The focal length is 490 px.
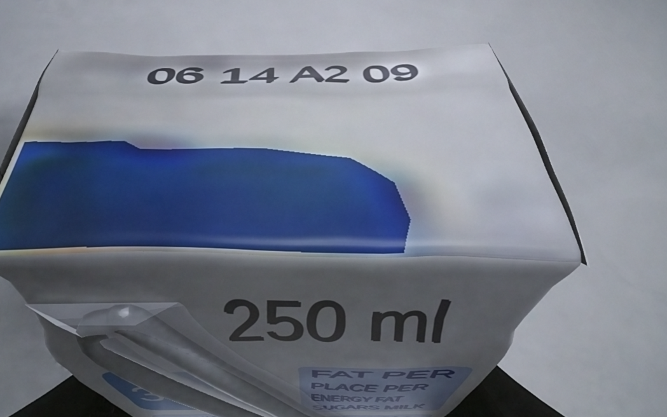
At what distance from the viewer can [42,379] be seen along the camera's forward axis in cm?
20.5

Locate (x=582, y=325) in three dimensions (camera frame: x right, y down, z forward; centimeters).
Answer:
(11.7, 5.5, 23.4)

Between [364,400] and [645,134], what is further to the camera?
[645,134]

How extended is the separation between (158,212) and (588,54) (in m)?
0.379

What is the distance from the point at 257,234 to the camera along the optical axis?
0.166ft

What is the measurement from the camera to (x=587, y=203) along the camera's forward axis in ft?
0.910

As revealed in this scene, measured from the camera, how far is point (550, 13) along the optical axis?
15.08 inches

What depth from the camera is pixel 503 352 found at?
6.8cm

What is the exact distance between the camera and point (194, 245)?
0.163 ft

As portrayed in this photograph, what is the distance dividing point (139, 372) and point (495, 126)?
0.056 m

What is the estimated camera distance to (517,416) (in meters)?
0.079

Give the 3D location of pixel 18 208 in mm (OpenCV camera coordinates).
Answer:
(-34, 0, 51)

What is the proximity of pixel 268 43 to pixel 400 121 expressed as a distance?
1.013ft

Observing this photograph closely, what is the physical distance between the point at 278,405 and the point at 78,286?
41mm

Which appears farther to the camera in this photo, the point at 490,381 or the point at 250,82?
the point at 490,381

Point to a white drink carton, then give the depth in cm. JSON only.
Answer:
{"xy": [121, 210], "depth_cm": 5.1}

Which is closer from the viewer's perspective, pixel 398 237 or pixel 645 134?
pixel 398 237

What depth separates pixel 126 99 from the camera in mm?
62
